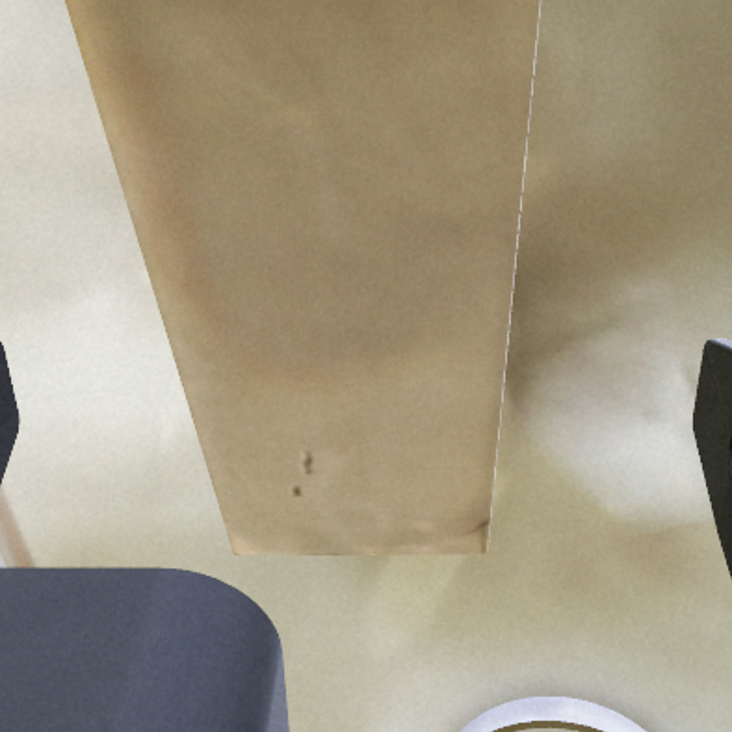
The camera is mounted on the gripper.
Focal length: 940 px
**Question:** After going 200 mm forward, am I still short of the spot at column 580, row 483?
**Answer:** No.

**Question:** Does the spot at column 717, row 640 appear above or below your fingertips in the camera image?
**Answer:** Below.

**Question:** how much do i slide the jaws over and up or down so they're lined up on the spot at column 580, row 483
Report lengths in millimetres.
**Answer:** Right by 57 mm, then down by 103 mm.

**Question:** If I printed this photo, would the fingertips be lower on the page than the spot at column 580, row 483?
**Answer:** No.

